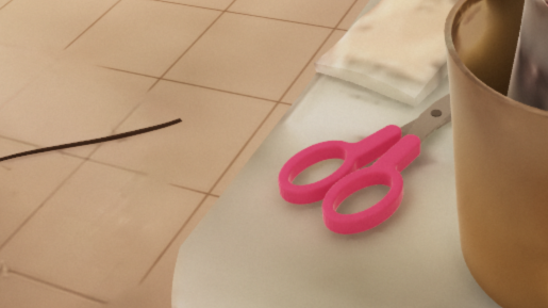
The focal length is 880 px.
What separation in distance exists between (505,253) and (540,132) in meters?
0.066

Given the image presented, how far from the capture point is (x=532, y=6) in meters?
0.309

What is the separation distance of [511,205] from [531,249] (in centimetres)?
2.0

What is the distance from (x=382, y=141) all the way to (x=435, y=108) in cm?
4.1

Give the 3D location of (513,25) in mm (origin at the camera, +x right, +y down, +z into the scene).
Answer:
(104, -56, 379)

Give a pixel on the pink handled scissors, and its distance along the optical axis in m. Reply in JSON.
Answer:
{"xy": [401, 154], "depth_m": 0.434}

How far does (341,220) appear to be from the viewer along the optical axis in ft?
1.320

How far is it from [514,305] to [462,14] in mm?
119

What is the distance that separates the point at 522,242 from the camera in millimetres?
331

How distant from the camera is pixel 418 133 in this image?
0.449 meters

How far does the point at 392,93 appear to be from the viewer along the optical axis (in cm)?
48.3

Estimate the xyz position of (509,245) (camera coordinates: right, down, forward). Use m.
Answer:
(0.091, 0.035, 0.338)

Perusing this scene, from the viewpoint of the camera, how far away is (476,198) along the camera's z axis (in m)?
0.343

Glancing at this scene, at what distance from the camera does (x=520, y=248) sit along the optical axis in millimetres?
334

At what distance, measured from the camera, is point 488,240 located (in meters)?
0.348
